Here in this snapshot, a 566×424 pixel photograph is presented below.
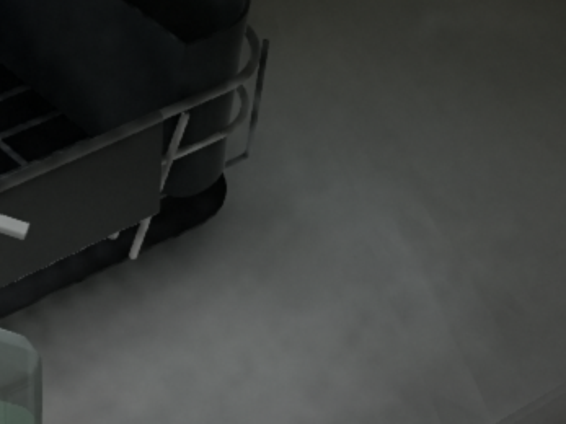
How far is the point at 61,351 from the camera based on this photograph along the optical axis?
1191mm

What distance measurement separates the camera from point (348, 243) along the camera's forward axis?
127.7 cm

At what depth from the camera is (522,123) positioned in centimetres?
137.9

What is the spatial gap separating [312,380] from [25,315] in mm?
154

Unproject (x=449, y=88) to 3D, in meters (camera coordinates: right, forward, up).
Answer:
(0.099, 1.402, 0.074)

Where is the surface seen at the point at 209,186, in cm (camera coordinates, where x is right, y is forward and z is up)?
(-4.0, 126.6, 1.4)

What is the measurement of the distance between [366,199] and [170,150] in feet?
0.560

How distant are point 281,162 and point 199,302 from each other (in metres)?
0.135

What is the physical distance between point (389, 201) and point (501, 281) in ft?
0.288

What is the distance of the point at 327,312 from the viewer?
123.0 centimetres

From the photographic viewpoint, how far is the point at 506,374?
120.1cm

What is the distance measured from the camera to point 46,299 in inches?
48.15

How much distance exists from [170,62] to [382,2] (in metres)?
0.342

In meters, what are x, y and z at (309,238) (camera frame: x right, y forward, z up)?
(0.014, 1.278, -0.015)

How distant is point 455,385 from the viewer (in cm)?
119.1

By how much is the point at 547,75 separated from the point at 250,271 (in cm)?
26.9

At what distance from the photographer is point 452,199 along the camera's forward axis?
1.315 m

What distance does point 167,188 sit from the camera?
1.209 m
